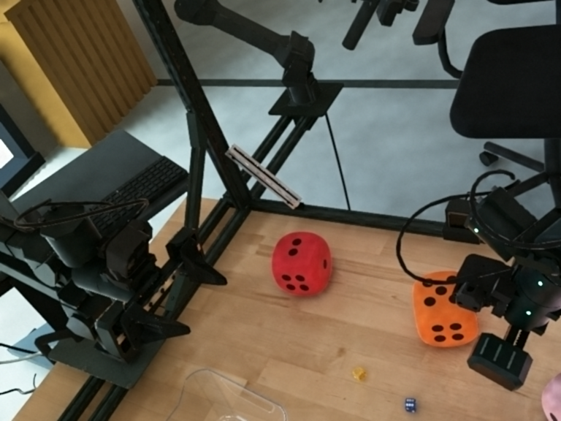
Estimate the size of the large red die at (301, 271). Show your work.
Actual span ~ 10.5 cm
Opposite edges: (301, 231), (301, 295)
Apparent span = 295 - 231 = 64 px
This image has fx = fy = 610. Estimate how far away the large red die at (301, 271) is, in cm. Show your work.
Distance from the camera = focal length * actual span / apparent span = 610 * 10.5 / 64 = 100.1 cm
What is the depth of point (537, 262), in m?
0.58
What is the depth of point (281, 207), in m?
1.18
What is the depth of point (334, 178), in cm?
241.6
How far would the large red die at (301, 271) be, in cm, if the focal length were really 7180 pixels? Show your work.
Distance from the camera = focal length * actual span / apparent span = 7180 * 10.5 / 64 = 1178.0 cm
